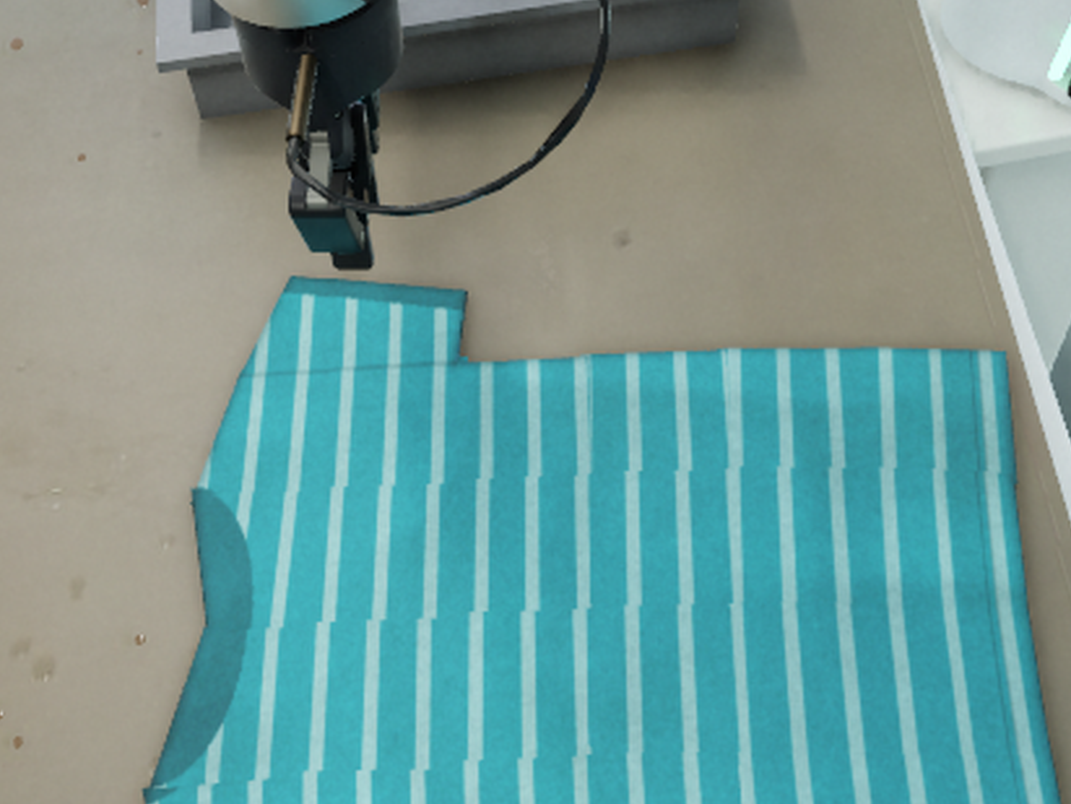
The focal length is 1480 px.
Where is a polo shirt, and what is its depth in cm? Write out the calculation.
Position in the image: (599, 599)
Edge pixels: (174, 710), (1026, 594)
Apparent size = √((1026 − 174)² + (710 − 594)²) = 860 px
Actual size ≈ 42.4 cm
Depth = focal length × actual size / apparent size = 1480 × 42.4 / 860 = 73.0 cm
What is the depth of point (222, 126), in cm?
95.8
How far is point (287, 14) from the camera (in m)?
0.617
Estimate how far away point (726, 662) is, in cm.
72.5
